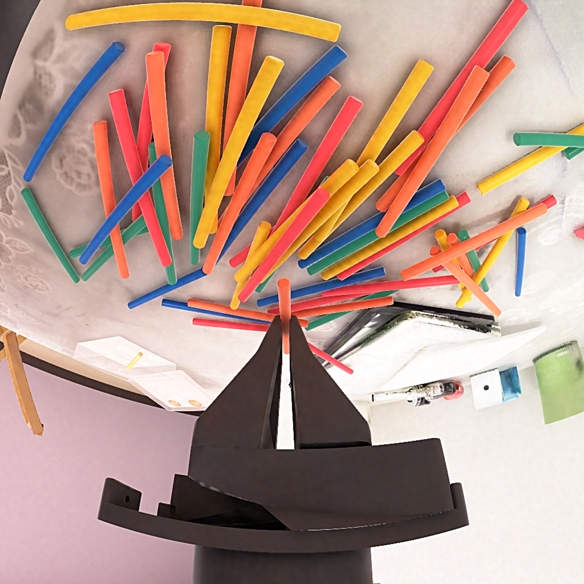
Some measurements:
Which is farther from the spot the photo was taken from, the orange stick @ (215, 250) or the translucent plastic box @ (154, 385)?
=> The translucent plastic box
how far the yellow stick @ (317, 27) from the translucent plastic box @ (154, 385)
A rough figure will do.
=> About 0.38 meters
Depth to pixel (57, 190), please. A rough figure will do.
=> About 0.10 meters
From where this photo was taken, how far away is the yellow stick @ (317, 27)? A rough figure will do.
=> About 0.05 meters
